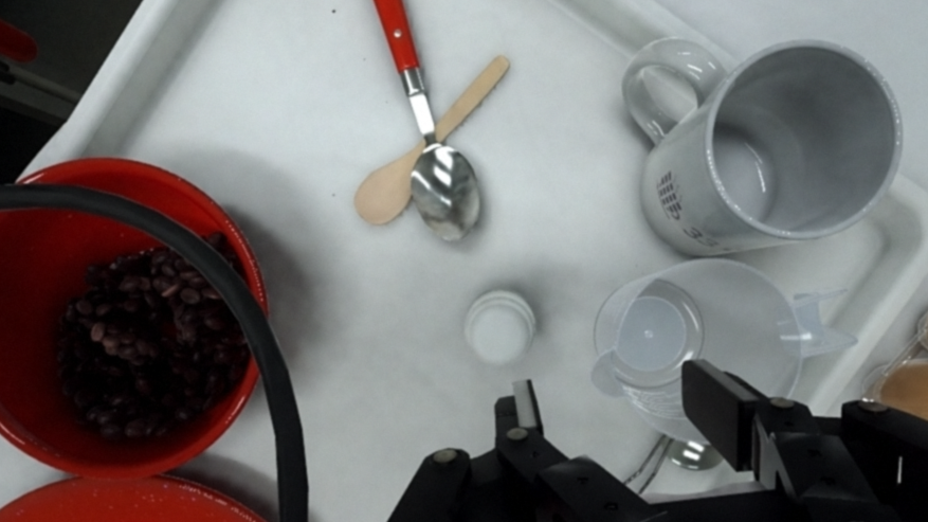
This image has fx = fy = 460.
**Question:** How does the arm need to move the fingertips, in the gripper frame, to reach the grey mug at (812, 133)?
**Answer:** 122 mm right / 100 mm up / 86 mm forward

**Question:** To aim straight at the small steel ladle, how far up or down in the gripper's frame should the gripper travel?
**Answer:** 88 mm down

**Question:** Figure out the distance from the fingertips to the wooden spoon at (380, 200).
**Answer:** approx. 186 mm

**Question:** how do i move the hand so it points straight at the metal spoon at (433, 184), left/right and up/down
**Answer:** 74 mm left / 77 mm up

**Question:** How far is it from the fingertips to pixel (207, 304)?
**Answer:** approx. 226 mm

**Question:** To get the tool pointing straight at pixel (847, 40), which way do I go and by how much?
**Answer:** 180 mm right / 162 mm up

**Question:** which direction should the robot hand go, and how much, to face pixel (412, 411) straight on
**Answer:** 89 mm left / 61 mm down

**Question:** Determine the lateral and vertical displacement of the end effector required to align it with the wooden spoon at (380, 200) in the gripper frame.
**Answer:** 106 mm left / 67 mm up

